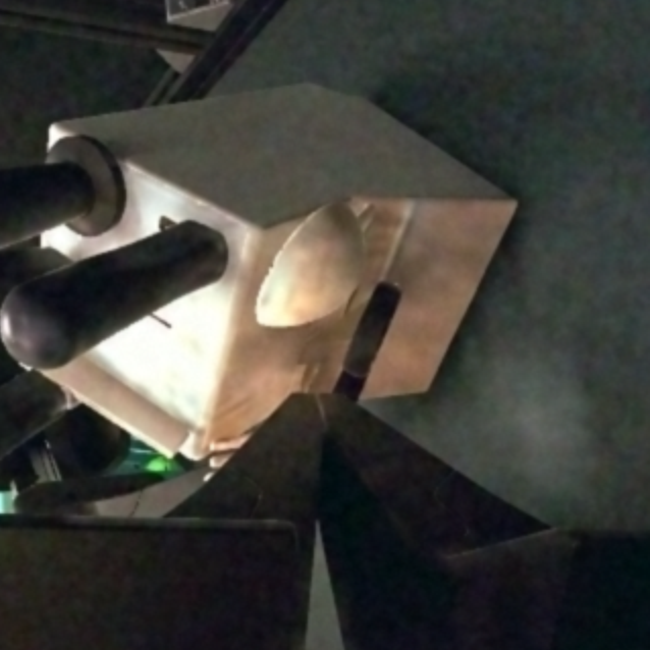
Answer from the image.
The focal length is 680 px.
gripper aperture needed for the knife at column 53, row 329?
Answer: 1.5 centimetres.
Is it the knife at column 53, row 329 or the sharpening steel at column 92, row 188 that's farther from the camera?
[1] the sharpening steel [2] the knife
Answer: [1] the sharpening steel
